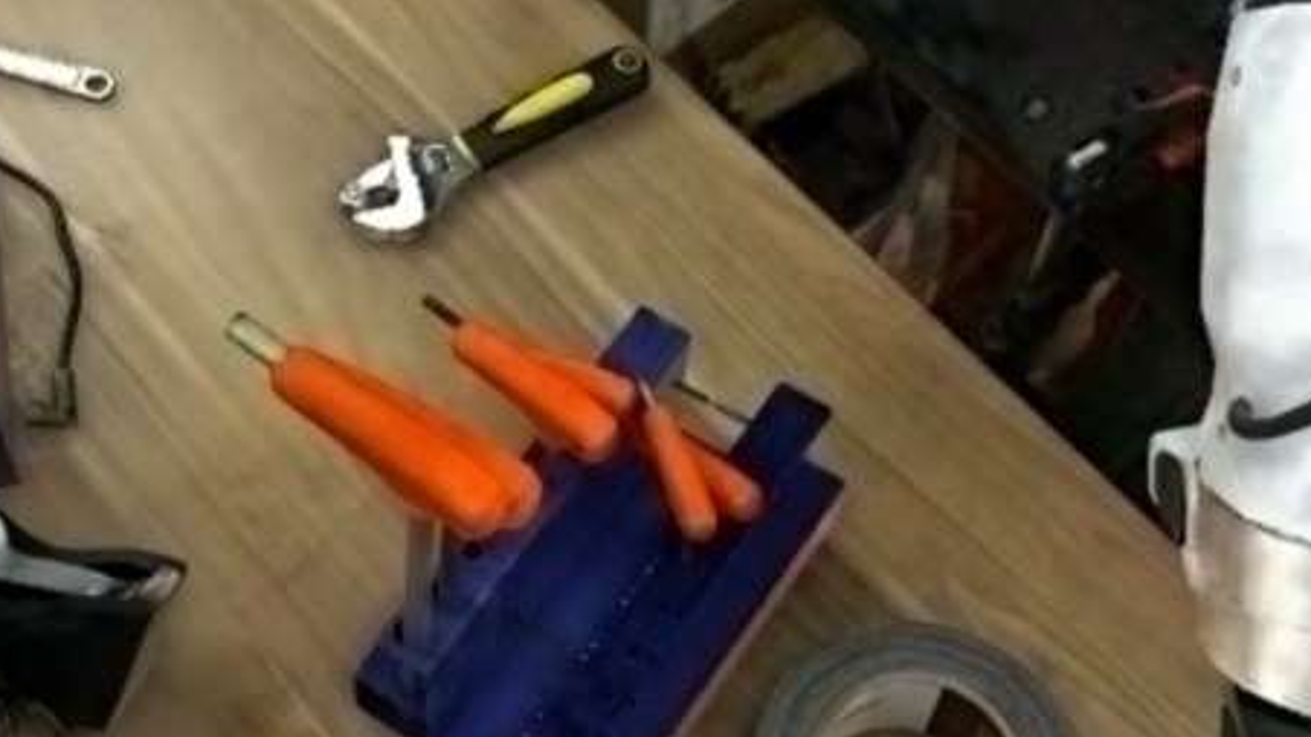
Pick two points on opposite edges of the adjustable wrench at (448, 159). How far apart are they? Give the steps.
Real size ~ 16.2 cm
Edge pixels: (354, 221), (621, 46)
Size in the image = sqrt((621 - 354)**2 + (221 - 46)**2) = 319 px
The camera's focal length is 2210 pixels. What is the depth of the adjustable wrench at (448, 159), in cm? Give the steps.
Depth = focal length * real size / size in the image = 2210 * 16.2 / 319 = 112.2 cm
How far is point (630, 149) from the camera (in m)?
1.08
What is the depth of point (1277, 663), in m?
0.52
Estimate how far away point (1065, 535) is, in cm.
96.9
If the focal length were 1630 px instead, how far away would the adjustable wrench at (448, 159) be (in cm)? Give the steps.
Depth = focal length * real size / size in the image = 1630 * 16.2 / 319 = 82.8 cm
